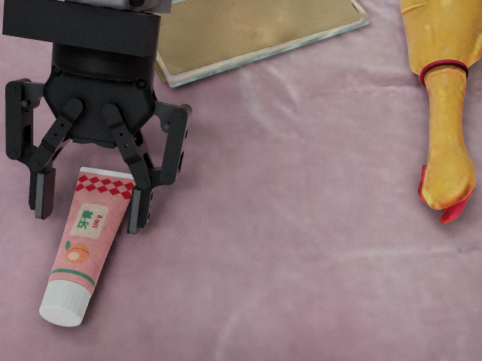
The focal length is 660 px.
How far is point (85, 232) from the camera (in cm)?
51.3
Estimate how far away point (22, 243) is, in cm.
53.2
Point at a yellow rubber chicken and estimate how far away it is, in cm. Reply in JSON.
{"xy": [441, 53], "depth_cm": 60.1}
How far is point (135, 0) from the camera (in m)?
0.42
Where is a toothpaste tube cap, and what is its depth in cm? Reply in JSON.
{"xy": [63, 301], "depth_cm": 47.4}
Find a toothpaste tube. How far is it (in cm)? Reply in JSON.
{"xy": [77, 265], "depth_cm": 49.2}
